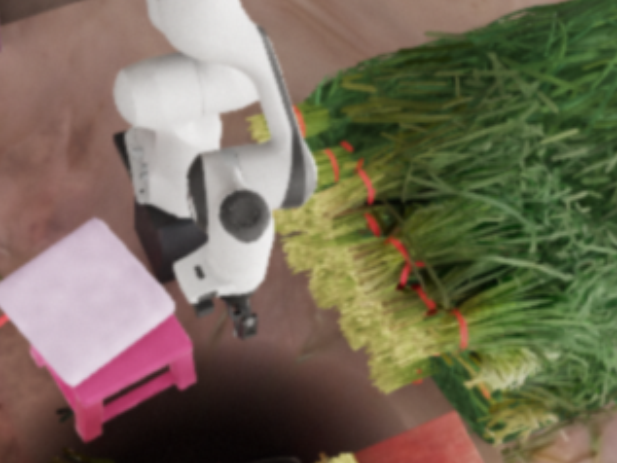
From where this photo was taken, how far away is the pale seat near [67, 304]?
around 213 cm
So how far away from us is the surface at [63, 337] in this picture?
around 210 cm
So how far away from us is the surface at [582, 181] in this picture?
around 214 cm
